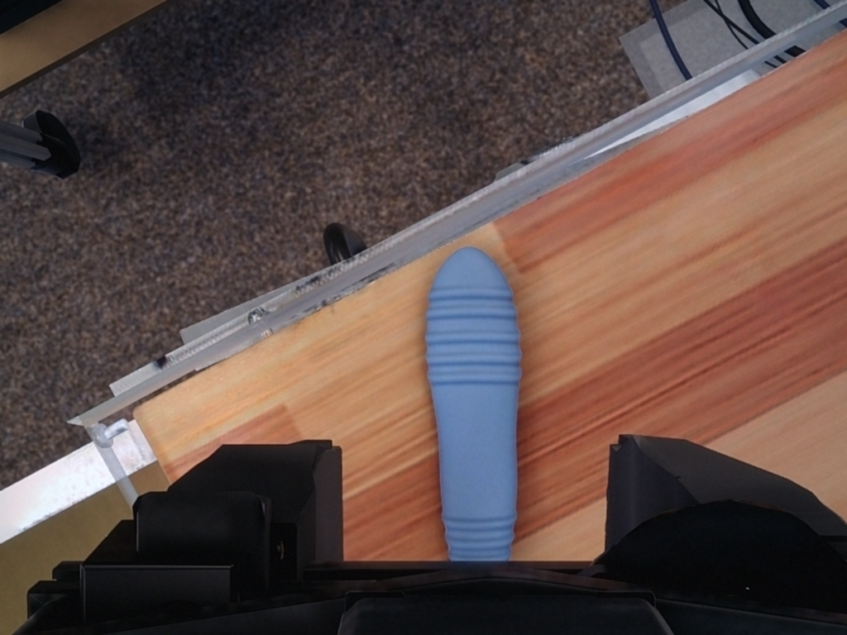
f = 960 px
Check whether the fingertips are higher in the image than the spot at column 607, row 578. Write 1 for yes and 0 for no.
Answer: 1
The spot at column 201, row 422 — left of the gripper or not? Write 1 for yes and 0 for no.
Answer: 1
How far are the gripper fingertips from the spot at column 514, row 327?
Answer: 86mm
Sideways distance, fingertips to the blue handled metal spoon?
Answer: right: 4mm
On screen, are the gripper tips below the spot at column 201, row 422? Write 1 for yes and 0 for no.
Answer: 1
